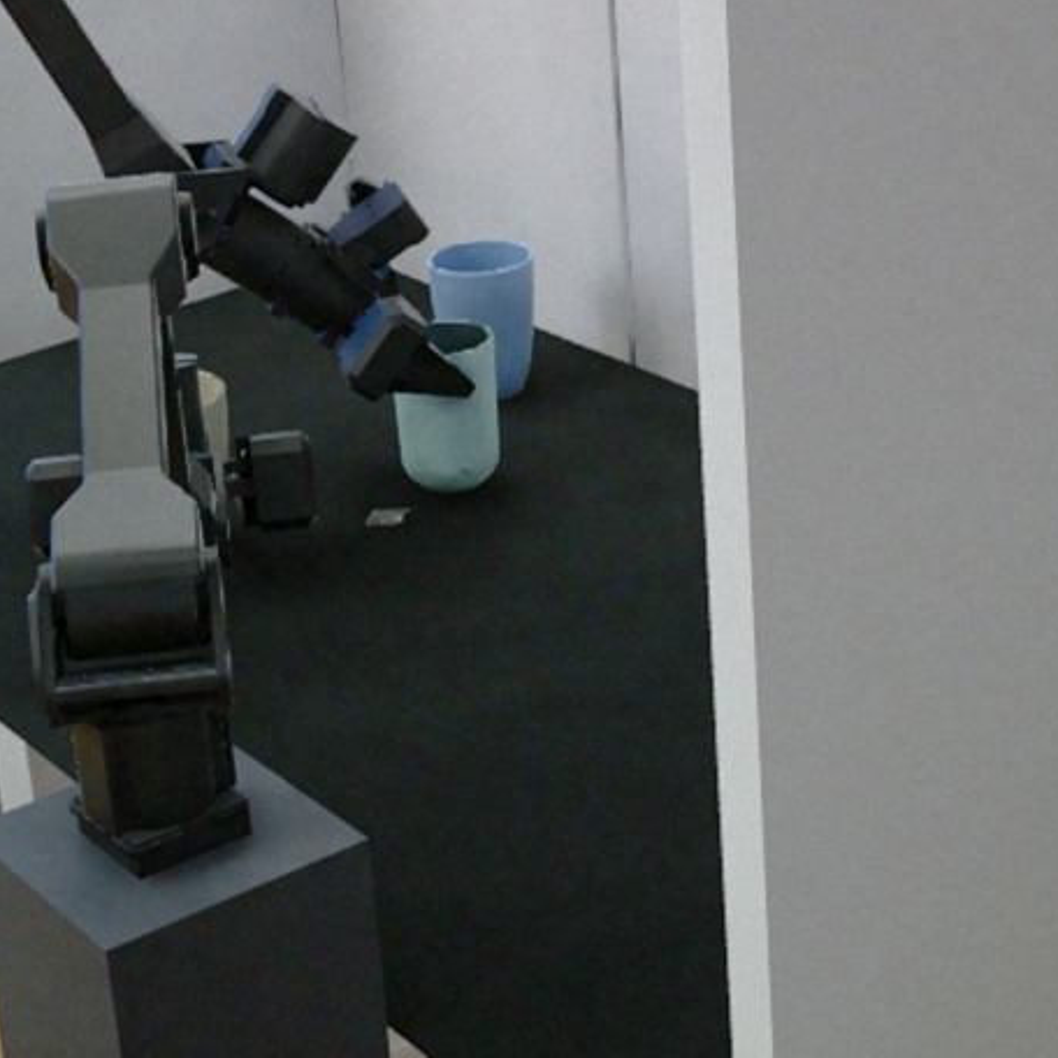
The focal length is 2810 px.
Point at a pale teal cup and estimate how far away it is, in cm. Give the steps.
Pixel: (428, 428)
Endpoints: (397, 408), (496, 403)
Apparent size = sqrt((496 - 397)**2 + (408 - 403)**2) = 99 px
Real size ~ 6.8 cm
Depth = focal length * real size / apparent size = 2810 * 6.8 / 99 = 193.0 cm
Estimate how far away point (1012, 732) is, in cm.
111.1
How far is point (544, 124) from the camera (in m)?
2.160
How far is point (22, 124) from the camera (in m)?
2.257
